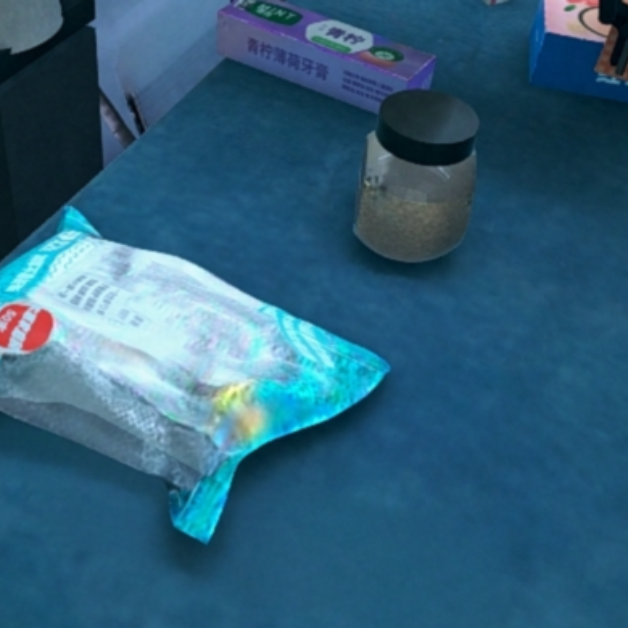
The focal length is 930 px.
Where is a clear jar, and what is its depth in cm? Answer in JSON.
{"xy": [422, 214], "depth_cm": 59.2}
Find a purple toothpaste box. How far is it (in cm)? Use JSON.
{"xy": [314, 41], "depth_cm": 77.5}
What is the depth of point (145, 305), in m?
0.518
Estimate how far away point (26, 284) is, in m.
0.517
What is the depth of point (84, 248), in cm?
55.8
